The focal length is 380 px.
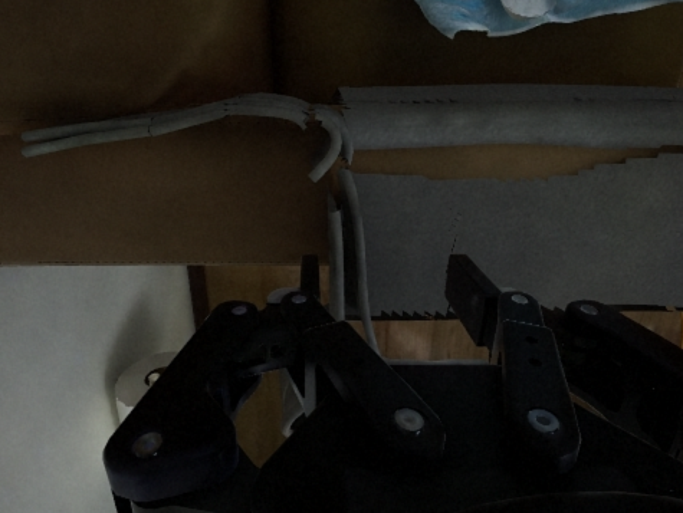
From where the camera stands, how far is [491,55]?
1.438 ft

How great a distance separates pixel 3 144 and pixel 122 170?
0.235 feet

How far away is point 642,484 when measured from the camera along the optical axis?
0.07 metres

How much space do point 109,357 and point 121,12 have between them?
0.48m

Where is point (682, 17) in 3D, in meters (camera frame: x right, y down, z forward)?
(0.393, -0.280, 0.450)

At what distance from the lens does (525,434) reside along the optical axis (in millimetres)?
75

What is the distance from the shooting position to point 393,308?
0.26 m

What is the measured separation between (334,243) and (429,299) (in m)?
0.12

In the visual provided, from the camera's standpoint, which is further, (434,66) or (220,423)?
(434,66)

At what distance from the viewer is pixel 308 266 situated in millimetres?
152

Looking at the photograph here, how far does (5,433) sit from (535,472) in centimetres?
44.8

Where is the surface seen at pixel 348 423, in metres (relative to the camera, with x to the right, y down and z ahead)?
(0.001, 0.034, 0.083)

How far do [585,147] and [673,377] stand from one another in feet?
0.60

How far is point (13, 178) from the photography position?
0.22 m

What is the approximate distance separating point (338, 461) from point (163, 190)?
8.05 inches

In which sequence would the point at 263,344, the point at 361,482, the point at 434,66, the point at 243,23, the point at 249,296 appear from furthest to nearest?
the point at 249,296 > the point at 434,66 > the point at 243,23 > the point at 263,344 > the point at 361,482

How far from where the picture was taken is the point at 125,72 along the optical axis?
0.652ft

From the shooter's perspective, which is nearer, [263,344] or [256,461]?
[263,344]

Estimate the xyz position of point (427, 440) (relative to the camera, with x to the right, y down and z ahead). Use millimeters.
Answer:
(15, 32, 72)

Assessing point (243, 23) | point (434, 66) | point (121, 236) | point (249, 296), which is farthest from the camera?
point (249, 296)

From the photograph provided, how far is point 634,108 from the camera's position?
0.763ft

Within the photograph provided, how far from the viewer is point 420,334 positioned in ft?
3.74

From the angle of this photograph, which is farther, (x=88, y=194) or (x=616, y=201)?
(x=616, y=201)
